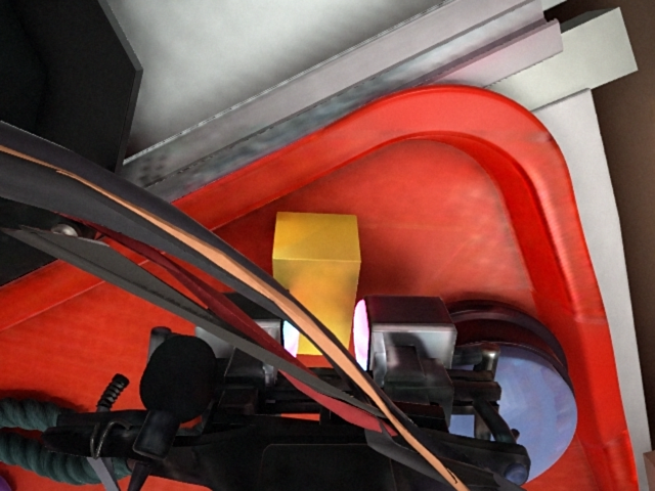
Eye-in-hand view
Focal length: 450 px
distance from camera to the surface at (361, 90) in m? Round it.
About 0.16 m.
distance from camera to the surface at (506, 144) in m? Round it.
About 0.15 m.
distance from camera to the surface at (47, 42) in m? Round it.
About 0.13 m.
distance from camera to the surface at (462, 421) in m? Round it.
About 0.17 m.
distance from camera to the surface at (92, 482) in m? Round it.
About 0.20 m.
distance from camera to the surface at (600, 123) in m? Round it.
About 0.21 m.
